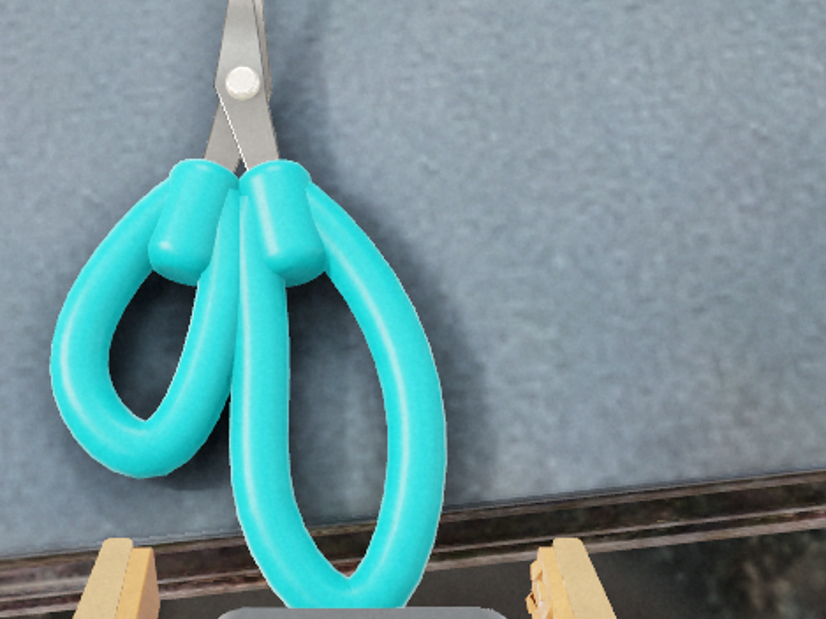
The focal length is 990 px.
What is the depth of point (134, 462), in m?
0.189
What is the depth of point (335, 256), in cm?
19.8
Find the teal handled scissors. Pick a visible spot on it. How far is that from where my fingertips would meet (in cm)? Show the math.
Where the fingertips would meet: at (342, 575), depth ~ 15.1 cm
Teal handled scissors: at (240, 335), depth ~ 19.4 cm
Forward = object depth - fingertip depth = 19.4 - 15.1 = 4.3 cm
Right of the fingertips ~ -1.9 cm
Down from the fingertips ~ -4.1 cm
Distance = sqrt(forward**2 + right**2 + down**2) = sqrt(4.3**2 + (-1.9)**2 + (-4.1)**2) = 6.2 cm
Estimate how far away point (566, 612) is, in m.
0.136
